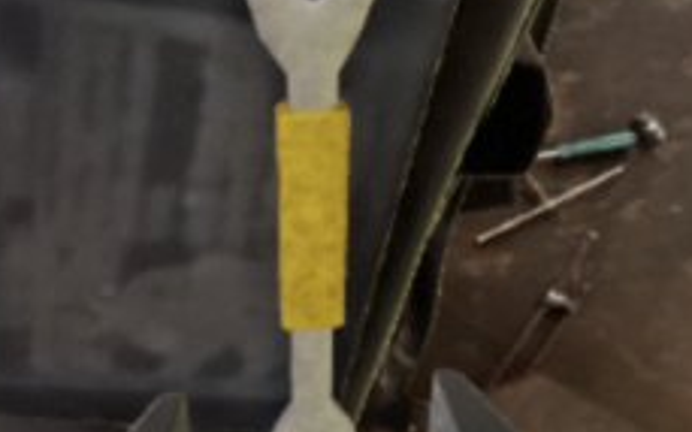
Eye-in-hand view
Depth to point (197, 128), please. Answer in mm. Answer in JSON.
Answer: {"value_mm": 151}
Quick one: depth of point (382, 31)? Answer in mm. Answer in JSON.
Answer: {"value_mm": 148}
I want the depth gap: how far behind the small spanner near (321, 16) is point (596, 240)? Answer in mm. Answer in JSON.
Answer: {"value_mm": 967}
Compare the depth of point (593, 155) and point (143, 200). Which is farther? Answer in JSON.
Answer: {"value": "point (593, 155)"}
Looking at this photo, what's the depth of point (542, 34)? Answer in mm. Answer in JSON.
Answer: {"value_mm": 548}
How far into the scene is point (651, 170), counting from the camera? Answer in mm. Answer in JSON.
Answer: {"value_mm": 1072}
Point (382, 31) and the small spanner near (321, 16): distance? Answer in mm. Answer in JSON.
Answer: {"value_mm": 14}
